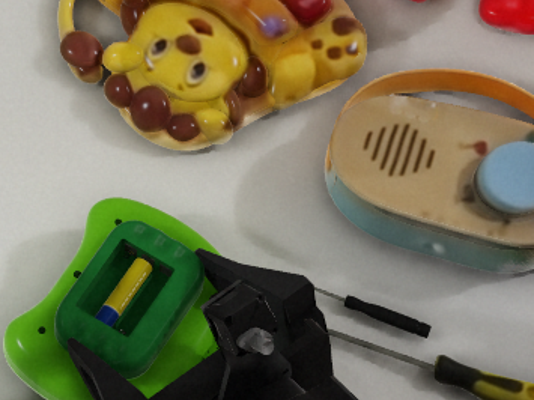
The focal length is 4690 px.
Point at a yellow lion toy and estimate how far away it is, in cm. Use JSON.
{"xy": [257, 54], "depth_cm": 256.0}
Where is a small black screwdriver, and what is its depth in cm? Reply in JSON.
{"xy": [418, 327], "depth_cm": 250.4}
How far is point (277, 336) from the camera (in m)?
2.44
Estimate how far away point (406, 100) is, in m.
2.53
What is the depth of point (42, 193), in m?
2.54
